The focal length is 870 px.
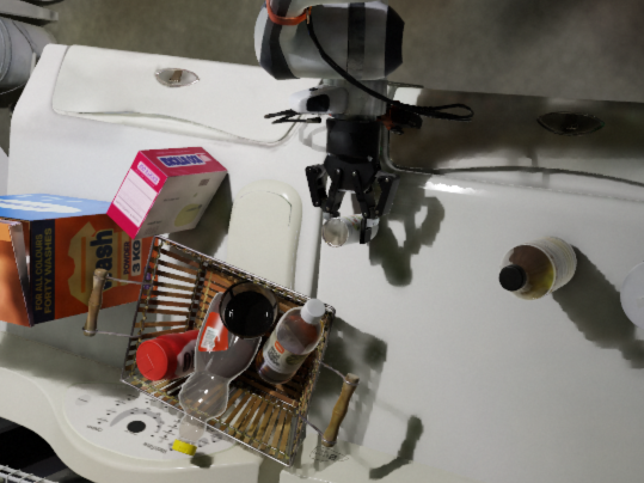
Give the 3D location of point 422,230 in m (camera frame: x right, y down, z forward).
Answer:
(0.145, -0.016, 1.247)

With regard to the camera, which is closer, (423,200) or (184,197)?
(423,200)

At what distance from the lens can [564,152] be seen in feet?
3.83

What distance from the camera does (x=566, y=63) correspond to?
2.01 m

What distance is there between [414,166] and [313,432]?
1.478 feet

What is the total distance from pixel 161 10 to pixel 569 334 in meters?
1.84

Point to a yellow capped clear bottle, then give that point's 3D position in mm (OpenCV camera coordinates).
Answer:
(214, 372), at (-162, 198, 1318)

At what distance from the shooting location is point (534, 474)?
1.20 m

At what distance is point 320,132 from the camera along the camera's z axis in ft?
4.41

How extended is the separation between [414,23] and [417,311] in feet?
3.75

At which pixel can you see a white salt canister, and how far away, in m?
(349,232), 1.173 m

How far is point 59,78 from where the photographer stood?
1624 mm

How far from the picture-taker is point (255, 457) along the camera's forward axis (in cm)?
133.6

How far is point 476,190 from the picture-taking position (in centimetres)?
120.1

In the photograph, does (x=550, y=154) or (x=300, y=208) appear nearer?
(x=550, y=154)

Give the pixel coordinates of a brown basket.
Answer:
(227,277)

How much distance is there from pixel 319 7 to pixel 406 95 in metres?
0.33

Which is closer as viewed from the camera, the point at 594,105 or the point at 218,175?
the point at 594,105

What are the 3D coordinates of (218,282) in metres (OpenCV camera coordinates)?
(-0.168, 0.067, 1.409)

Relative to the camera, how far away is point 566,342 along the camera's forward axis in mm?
1156
